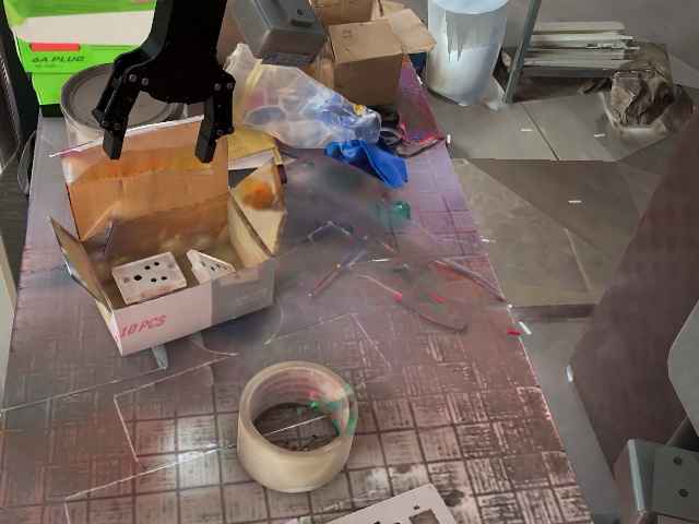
Along the camera's viewing axis, pixel x=190, y=123 is 0.758m out.
Of pixel x=257, y=314 and the clear tape roll near x=257, y=395, the camera is farther from pixel x=257, y=314.
Seen from the camera, of pixel x=294, y=176 and pixel x=262, y=212 the further one is pixel x=294, y=176.
Pixel x=162, y=262 is farther from the camera than pixel x=329, y=480 by 0.115m.
